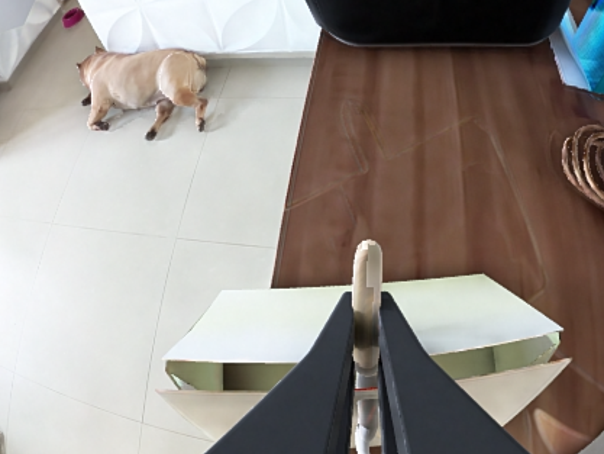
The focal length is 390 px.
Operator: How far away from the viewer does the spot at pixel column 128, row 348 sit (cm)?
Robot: 111.0
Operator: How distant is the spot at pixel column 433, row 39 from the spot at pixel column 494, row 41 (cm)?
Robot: 4.6
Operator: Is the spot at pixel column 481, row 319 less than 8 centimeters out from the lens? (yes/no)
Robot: No
